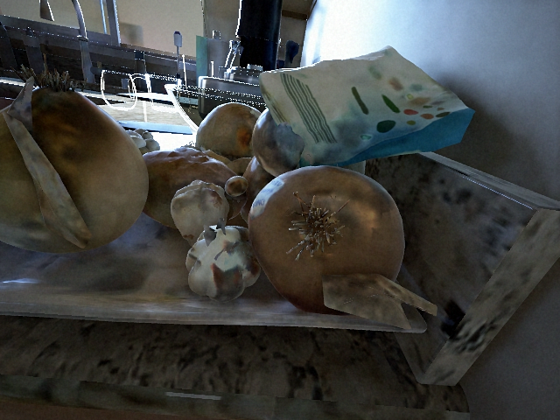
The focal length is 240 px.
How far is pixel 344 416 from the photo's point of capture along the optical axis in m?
0.117

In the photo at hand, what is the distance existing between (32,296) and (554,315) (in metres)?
0.222

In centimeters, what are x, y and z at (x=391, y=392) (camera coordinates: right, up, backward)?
(5.6, -9.2, -12.2)

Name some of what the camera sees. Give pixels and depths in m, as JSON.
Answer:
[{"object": "brown onion", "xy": [310, 218], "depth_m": 0.108}, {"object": "garlic bulb", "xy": [211, 200], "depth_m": 0.165}]

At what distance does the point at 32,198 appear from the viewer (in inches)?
4.59

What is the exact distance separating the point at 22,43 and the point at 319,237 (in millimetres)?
2102

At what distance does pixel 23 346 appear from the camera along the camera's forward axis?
113 mm

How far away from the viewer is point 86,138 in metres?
0.128

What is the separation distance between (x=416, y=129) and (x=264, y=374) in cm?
15.1

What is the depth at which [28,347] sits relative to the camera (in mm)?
113

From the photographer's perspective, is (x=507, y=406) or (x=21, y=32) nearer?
(x=507, y=406)

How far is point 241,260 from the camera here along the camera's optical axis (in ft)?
0.415

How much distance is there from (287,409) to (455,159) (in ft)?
0.559

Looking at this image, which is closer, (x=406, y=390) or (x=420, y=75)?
(x=406, y=390)

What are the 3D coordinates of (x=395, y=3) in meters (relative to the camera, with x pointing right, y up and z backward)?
(0.128, 0.229, -0.268)

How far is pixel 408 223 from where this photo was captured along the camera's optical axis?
0.496 feet

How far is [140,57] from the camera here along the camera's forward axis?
4.246ft

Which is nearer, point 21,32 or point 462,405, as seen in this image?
point 462,405
